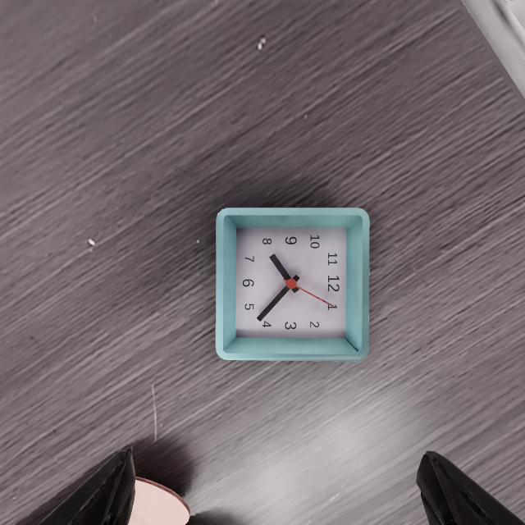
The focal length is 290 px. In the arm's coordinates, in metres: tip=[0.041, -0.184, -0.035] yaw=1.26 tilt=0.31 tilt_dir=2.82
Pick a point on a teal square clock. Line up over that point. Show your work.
Teal square clock: at (314, 313)
Where the gripper would land: (273, 388)
Gap right in the image ≈ 0.016 m
Gap up in the image ≈ 0.041 m
Image right, in the arm's axes = (cos(yaw), sin(yaw)) = (cos(1.26), sin(1.26)) = (0.306, 0.952)
Image up, in the arm's axes = (-sin(yaw), cos(yaw)) = (-0.952, 0.306)
Move = gap right * image right + gap up * image up = 0.016 * (0.306, 0.952) + 0.041 * (-0.952, 0.306) = (-0.034, 0.028) m
Target = tip + move = (0.041, -0.184) + (-0.034, 0.028) = (0.007, -0.156) m
Length of the move = sqrt((-0.034)^2 + 0.028^2) = 0.044 m
Lined up before moving (within 0.02 m)? 0.044 >= 0.02, so no
